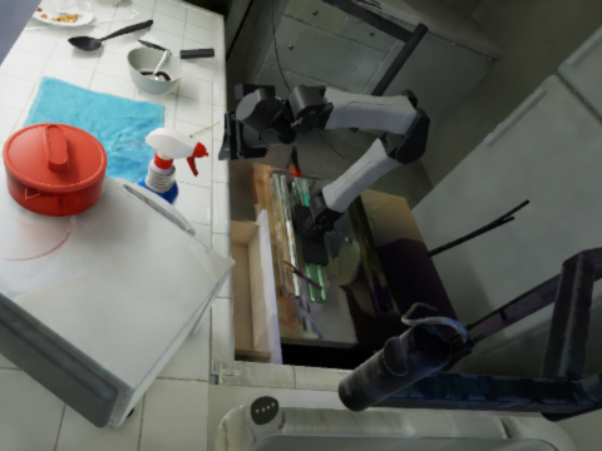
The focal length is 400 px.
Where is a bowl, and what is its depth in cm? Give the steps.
Position in the image: (141, 62)
Opposite edges: (126, 58), (176, 83)
Size in pixels = √((176 - 126)² + (83 - 58)²) = 56 px
Physical size ≈ 14.3 cm
Distance = focal length · physical size / size in pixels = 400 · 14.3 / 56 = 102.1 cm
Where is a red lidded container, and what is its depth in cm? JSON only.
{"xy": [64, 162], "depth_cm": 49.8}
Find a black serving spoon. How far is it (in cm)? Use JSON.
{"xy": [88, 44], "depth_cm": 110.3}
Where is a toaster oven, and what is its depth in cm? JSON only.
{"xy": [67, 330], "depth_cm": 44.8}
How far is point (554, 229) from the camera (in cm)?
148.1
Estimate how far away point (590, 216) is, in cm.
137.8
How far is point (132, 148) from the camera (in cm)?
93.1
